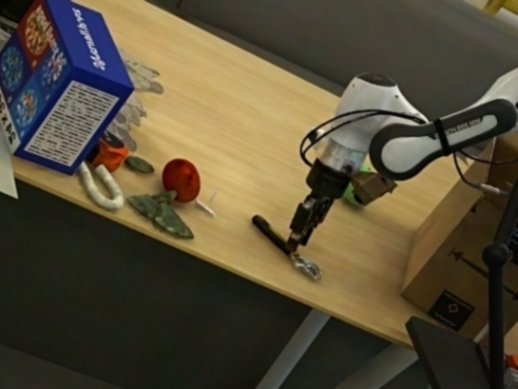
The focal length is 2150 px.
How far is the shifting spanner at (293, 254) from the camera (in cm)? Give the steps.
True size ≈ 16.8 cm
Endpoints: (252, 218), (320, 278)
Size in the image = √((320 - 252)² + (278 - 218)²) = 91 px
Distance from the camera = focal length × true size / size in the image = 2150 × 16.8 / 91 = 396.9 cm
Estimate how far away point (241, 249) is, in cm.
383.9
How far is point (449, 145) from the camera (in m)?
3.700
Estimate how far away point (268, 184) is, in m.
4.124
